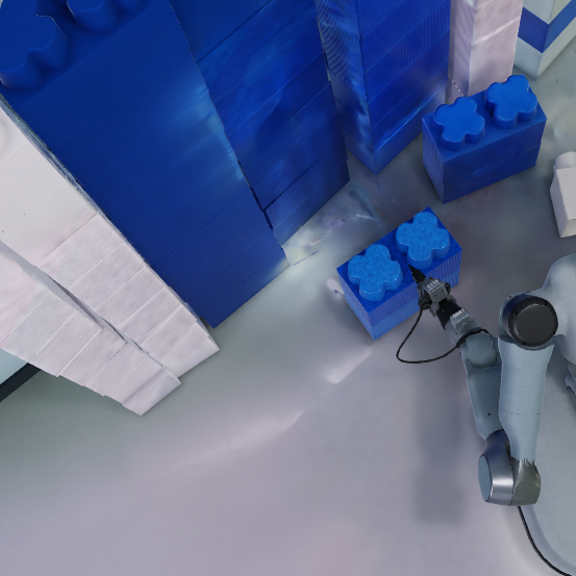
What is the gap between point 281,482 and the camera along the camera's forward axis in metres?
2.571

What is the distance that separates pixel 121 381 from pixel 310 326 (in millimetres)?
583

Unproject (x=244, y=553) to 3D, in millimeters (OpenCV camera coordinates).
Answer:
(-120, 731, 2531)

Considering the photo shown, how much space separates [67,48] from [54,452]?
1546 millimetres

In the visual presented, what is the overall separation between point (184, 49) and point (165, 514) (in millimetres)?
1454

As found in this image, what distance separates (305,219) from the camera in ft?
9.061

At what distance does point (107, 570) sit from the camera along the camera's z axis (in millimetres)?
2573

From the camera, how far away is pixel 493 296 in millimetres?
2635

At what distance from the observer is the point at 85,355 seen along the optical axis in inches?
84.66

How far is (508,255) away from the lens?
2.663 m

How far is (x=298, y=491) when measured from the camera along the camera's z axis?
2558mm

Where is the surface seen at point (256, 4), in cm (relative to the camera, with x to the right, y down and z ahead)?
(-5.9, -53.8, 176.4)

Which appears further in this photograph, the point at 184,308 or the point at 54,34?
the point at 184,308

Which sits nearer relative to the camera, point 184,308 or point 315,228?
point 184,308

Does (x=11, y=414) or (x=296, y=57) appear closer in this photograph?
(x=296, y=57)

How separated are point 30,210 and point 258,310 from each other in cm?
123.6

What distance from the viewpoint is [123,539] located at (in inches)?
102.02
